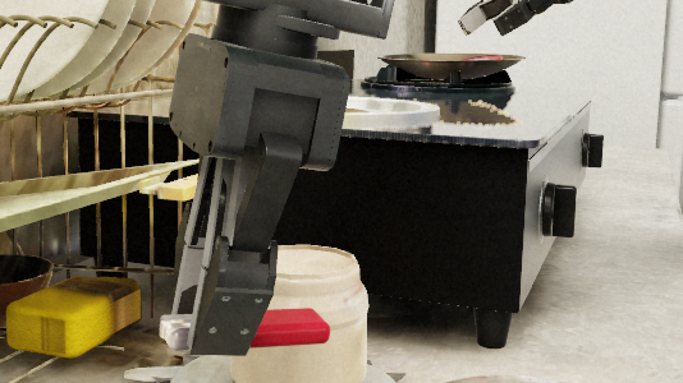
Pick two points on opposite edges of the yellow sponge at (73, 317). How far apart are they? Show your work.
True span ≈ 10.1 cm
Opposite edges: (6, 317), (141, 317)
Span in pixels = 141 − 6 = 135 px
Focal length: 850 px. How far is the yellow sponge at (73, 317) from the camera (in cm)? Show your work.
Depth = focal length × true span / span in pixels = 850 × 10.1 / 135 = 63.6 cm
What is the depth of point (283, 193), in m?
0.348
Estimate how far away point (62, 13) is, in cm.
52.9
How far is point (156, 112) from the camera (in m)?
0.732
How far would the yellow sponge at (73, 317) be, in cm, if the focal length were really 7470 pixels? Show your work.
Depth = focal length × true span / span in pixels = 7470 × 10.1 / 135 = 558.9 cm
